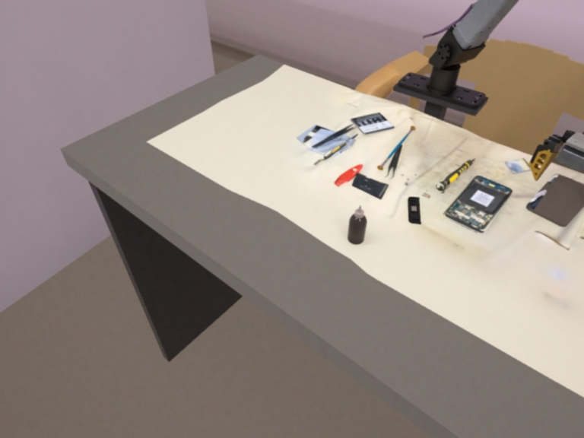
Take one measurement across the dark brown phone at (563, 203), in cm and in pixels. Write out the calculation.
Actual size ~ 7.8 cm
Edges: (543, 186), (576, 215)
Size in pixels = sqrt((576 - 543)**2 + (215 - 186)**2) = 44 px
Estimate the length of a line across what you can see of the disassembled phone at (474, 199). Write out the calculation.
Actual size ~ 7.4 cm
Edges: (462, 191), (496, 215)
Size in pixels = sqrt((496 - 462)**2 + (215 - 191)**2) = 42 px
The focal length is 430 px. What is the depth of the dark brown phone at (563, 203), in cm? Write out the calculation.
Depth = focal length * actual size / size in pixels = 430 * 7.8 / 44 = 76.2 cm
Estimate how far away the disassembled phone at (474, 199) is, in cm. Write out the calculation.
Depth = focal length * actual size / size in pixels = 430 * 7.4 / 42 = 75.8 cm
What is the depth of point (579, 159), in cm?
66.5
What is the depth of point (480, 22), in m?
0.866
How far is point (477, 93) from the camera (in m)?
1.027
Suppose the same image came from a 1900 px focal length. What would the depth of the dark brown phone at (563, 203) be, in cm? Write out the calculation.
Depth = focal length * actual size / size in pixels = 1900 * 7.8 / 44 = 336.8 cm
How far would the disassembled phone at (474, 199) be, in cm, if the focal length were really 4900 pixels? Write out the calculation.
Depth = focal length * actual size / size in pixels = 4900 * 7.4 / 42 = 863.3 cm
